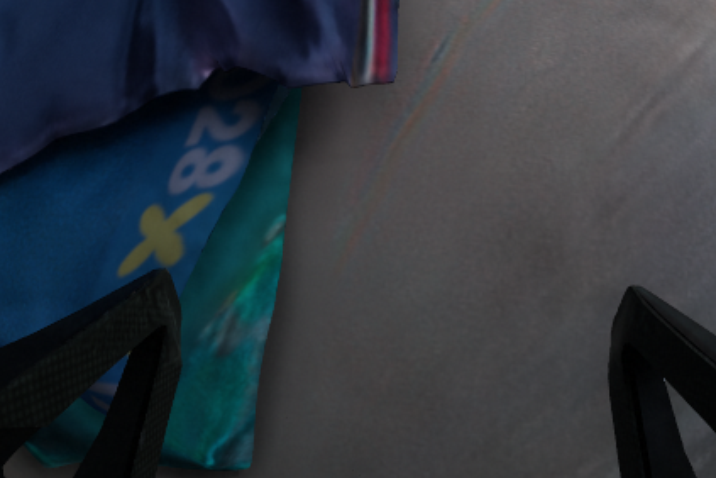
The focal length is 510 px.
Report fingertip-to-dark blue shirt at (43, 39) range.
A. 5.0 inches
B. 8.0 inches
B.
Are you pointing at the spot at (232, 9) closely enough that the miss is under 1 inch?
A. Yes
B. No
B.
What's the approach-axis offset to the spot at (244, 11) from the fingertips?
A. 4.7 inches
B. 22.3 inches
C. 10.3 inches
A.
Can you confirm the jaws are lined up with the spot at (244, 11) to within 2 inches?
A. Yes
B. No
B.
